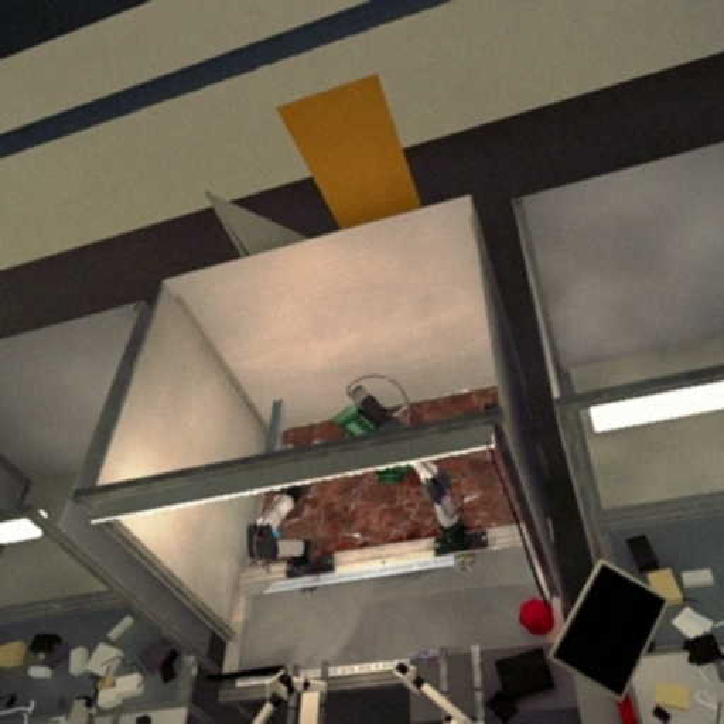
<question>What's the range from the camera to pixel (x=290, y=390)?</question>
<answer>About 11.1 feet</answer>
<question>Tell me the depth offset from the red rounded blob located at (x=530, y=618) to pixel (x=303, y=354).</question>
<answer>About 2.7 feet</answer>
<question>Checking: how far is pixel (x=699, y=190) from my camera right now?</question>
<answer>About 8.5 feet</answer>
